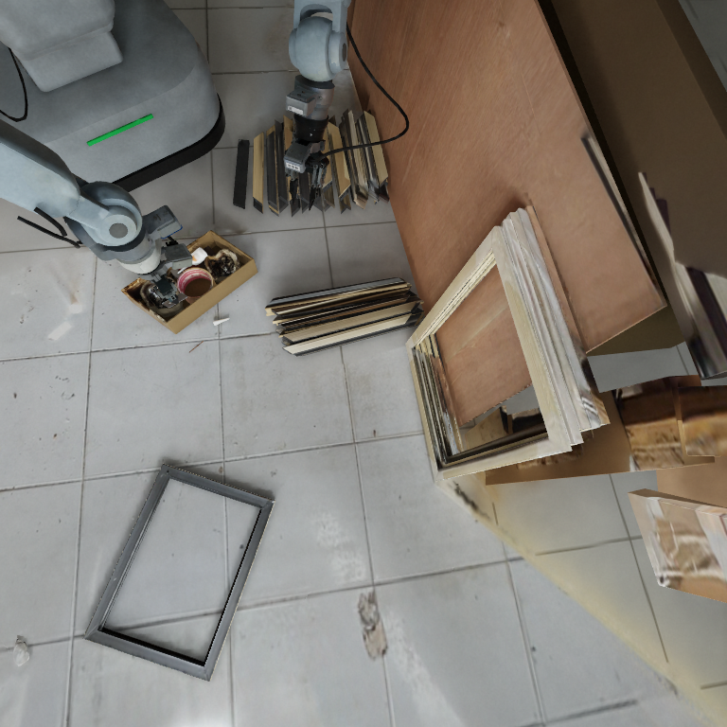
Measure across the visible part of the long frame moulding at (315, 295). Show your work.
Physical span ≈ 34.4 cm
Endpoints: (267, 304), (404, 281)
Span in the image = √((404 - 267)² + (304 - 281)²) = 139 px
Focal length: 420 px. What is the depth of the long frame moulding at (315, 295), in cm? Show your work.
Depth = focal length · physical span / span in the image = 420 · 34.4 / 139 = 103.9 cm
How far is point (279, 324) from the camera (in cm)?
101.6
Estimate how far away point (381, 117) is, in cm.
117.6
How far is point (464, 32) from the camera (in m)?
0.75
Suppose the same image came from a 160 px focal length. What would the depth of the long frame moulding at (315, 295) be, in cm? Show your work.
Depth = focal length · physical span / span in the image = 160 · 34.4 / 139 = 39.6 cm
